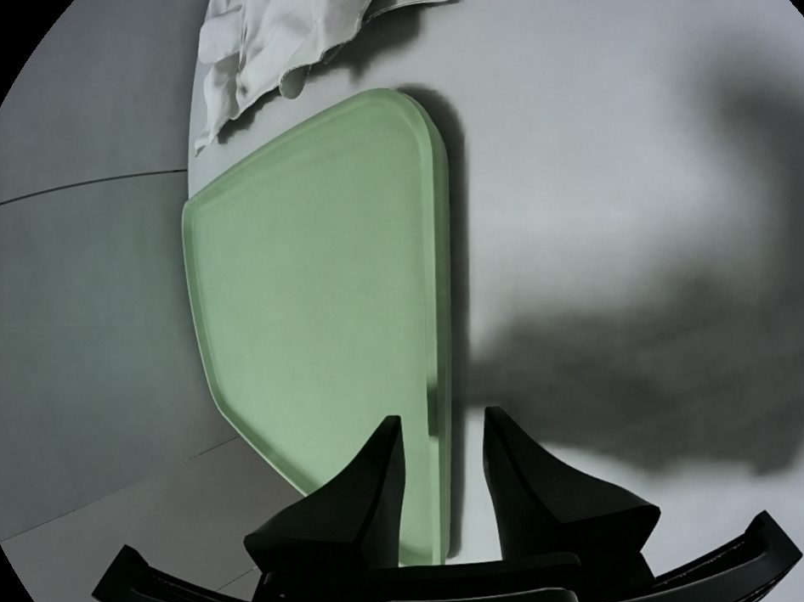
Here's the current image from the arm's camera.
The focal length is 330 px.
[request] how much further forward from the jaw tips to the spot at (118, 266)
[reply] 19cm
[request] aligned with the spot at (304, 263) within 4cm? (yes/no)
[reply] No
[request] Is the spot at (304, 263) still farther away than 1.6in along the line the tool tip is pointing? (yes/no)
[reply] Yes
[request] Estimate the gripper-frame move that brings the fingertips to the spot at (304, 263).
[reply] 7cm left / 5cm up / 8cm forward
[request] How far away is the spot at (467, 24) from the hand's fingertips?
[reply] 15cm
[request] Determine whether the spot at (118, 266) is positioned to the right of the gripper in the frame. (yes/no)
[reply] No
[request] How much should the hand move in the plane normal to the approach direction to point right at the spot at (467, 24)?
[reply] 1cm right / 15cm up
